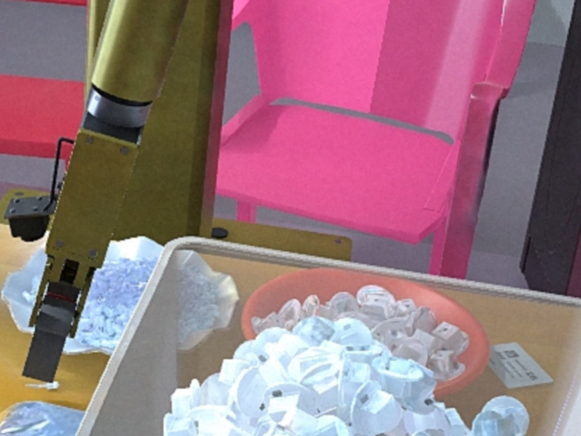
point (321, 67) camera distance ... 6.6 ft
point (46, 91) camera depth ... 6.5 ft
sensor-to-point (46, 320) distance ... 2.6 ft
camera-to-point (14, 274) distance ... 3.2 ft
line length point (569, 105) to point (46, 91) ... 2.9 ft
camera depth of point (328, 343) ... 2.5 ft
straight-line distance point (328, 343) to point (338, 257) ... 2.8 ft
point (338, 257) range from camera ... 5.2 ft
